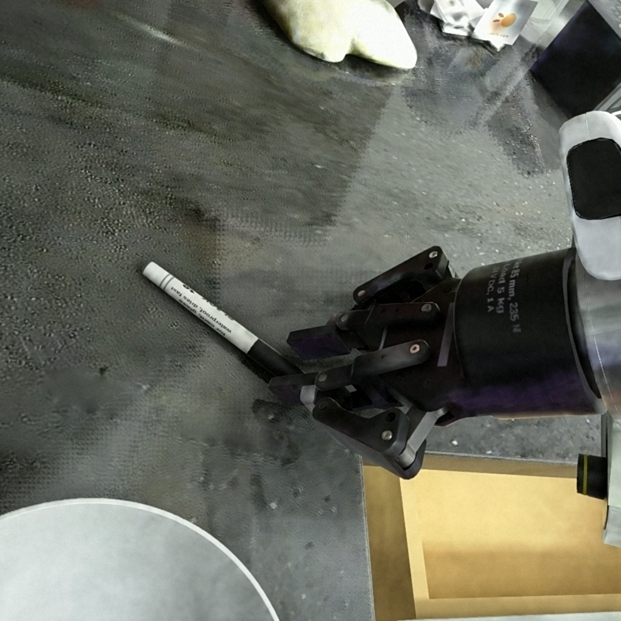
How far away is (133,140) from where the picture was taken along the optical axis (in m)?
0.431

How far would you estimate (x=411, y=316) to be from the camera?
31.6 centimetres

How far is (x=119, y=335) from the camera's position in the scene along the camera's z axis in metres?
0.358

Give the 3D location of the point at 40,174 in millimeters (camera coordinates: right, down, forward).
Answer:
(-172, -87, 390)

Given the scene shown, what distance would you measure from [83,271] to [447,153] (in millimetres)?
341

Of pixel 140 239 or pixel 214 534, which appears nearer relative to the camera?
pixel 214 534

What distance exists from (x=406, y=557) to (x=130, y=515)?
247 mm

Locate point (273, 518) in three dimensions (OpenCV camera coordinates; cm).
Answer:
(-2.0, 11.6, 34.0)

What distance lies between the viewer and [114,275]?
1.231ft

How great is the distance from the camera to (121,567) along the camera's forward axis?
285mm

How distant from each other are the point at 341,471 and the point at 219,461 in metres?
0.075

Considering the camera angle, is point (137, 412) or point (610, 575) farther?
point (610, 575)

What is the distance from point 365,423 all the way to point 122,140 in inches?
10.67

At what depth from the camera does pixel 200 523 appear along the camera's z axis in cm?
32.4

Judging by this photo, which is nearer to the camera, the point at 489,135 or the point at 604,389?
the point at 604,389

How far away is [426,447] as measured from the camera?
1.303 ft

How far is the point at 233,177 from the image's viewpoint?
1.469ft
